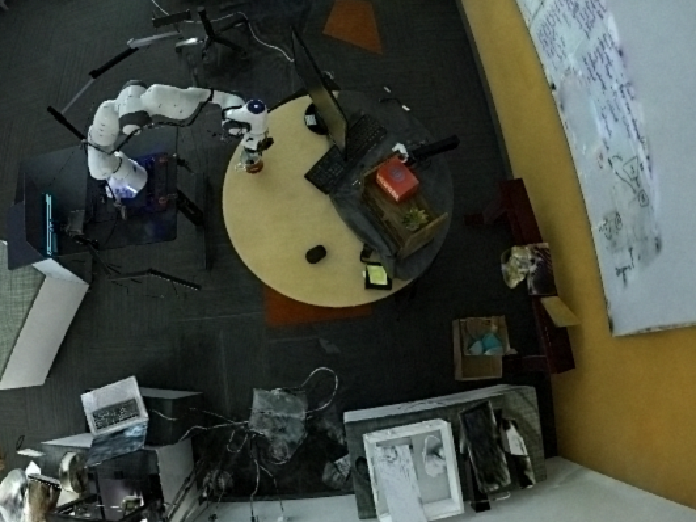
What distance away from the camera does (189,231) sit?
2.73m

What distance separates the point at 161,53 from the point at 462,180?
7.949 ft

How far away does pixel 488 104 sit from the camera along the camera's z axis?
2909 millimetres

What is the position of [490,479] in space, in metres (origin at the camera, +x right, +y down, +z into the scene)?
(0.613, 0.942, 1.735)

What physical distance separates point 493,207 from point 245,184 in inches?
54.83

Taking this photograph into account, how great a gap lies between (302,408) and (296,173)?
1313 millimetres

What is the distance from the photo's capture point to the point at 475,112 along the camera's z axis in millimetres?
2904

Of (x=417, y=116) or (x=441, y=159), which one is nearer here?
(x=441, y=159)

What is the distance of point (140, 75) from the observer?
2989 mm

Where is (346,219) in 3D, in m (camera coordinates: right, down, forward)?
(-0.006, -0.180, 1.974)

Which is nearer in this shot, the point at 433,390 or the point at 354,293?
the point at 354,293

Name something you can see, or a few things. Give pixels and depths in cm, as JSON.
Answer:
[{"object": "black keyboard", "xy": [329, 175], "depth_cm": 200.1}, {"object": "wooden shelf stand", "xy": [375, 194], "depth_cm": 173.0}, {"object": "white bin", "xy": [396, 464], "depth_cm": 171.7}]

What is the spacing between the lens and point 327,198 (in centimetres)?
200.6

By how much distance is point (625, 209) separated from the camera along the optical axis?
155.2 cm

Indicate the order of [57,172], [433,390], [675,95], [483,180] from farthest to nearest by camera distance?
1. [483,180]
2. [433,390]
3. [57,172]
4. [675,95]

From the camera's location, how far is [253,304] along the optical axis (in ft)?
8.63

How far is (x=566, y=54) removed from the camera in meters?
1.77

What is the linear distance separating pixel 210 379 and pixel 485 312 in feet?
5.52
